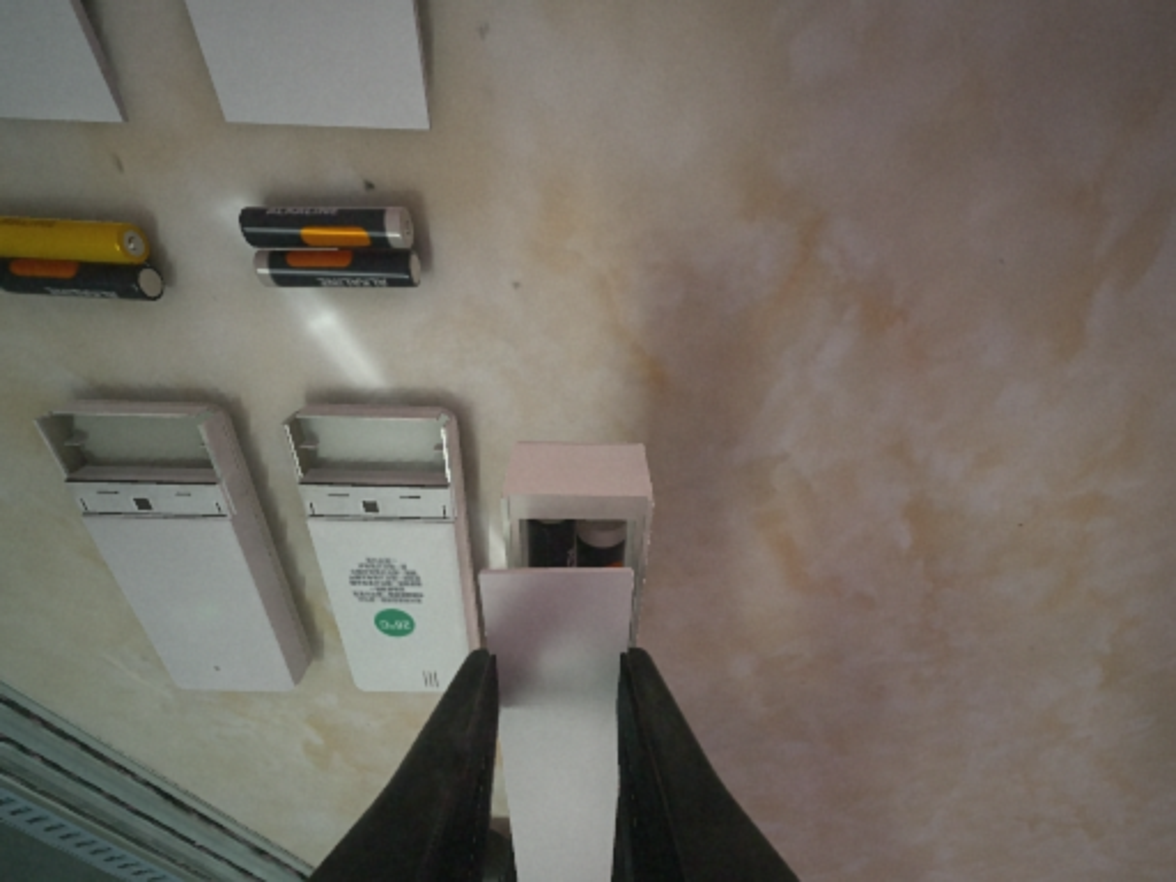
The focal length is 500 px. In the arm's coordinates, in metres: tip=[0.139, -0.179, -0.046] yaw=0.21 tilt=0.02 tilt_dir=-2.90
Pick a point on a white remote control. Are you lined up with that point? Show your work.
White remote control: at (377, 573)
Where the gripper would land: (562, 618)
Error right in the picture ≈ -0.071 m
Error up in the picture ≈ -0.044 m, after correcting for the viewing angle (in raw pixels, the point is above the landing spot)
Picture right, in the arm's axes = (cos(yaw), sin(yaw)) = (cos(0.21), sin(0.21)) = (0.978, 0.208)
Picture up, in the arm's axes = (-sin(yaw), cos(yaw)) = (-0.208, 0.978)
Move = error right × picture right + error up × picture up = -0.071 × (0.978, 0.208) + (-0.044) × (-0.208, 0.978) = (-0.060, -0.058) m
New position = tip + move = (0.139, -0.179) + (-0.060, -0.058) = (0.079, -0.237) m
Length of the move = √((-0.060)² + (-0.058)²) = 0.083 m
Lined up (within 0.02 m)? 0.083 ≥ 0.02, so no
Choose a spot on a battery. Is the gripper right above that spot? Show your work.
Battery: at (343, 272)
Where the gripper would land: (562, 618)
Error right in the picture ≈ -0.064 m
Error up in the picture ≈ 0.062 m
Picture right, in the arm's axes = (cos(yaw), sin(yaw)) = (cos(0.21), sin(0.21)) = (0.978, 0.208)
Picture up, in the arm's axes = (-sin(yaw), cos(yaw)) = (-0.208, 0.978)
Move = error right × picture right + error up × picture up = -0.064 × (0.978, 0.208) + 0.062 × (-0.208, 0.978) = (-0.075, 0.047) m
New position = tip + move = (0.139, -0.179) + (-0.075, 0.047) = (0.064, -0.132) m
Length of the move = √((-0.075)² + 0.047²) = 0.089 m
Lined up (within 0.02 m)? 0.089 ≥ 0.02, so no
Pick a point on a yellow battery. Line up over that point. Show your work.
Yellow battery: at (65, 244)
Where the gripper would land: (562, 618)
Error right in the picture ≈ -0.137 m
Error up in the picture ≈ 0.067 m
Picture right, in the arm's axes = (cos(yaw), sin(yaw)) = (cos(0.21), sin(0.21)) = (0.978, 0.208)
Picture up, in the arm's axes = (-sin(yaw), cos(yaw)) = (-0.208, 0.978)
Move = error right × picture right + error up × picture up = -0.137 × (0.978, 0.208) + 0.067 × (-0.208, 0.978) = (-0.148, 0.037) m
New position = tip + move = (0.139, -0.179) + (-0.148, 0.037) = (-0.009, -0.142) m
Length of the move = √((-0.148)² + 0.037²) = 0.153 m
Lined up already (within 0.02 m)? 0.153 ≥ 0.02, so no
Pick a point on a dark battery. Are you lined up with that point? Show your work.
Dark battery: at (58, 281)
Where the gripper would land: (562, 618)
Error right in the picture ≈ -0.143 m
Error up in the picture ≈ 0.057 m
Picture right, in the arm's axes = (cos(yaw), sin(yaw)) = (cos(0.21), sin(0.21)) = (0.978, 0.208)
Picture up, in the arm's axes = (-sin(yaw), cos(yaw)) = (-0.208, 0.978)
Move = error right × picture right + error up × picture up = -0.143 × (0.978, 0.208) + 0.057 × (-0.208, 0.978) = (-0.152, 0.026) m
New position = tip + move = (0.139, -0.179) + (-0.152, 0.026) = (-0.013, -0.153) m
Length of the move = √((-0.152)² + 0.026²) = 0.154 m
Lined up (within 0.02 m)? 0.154 ≥ 0.02, so no
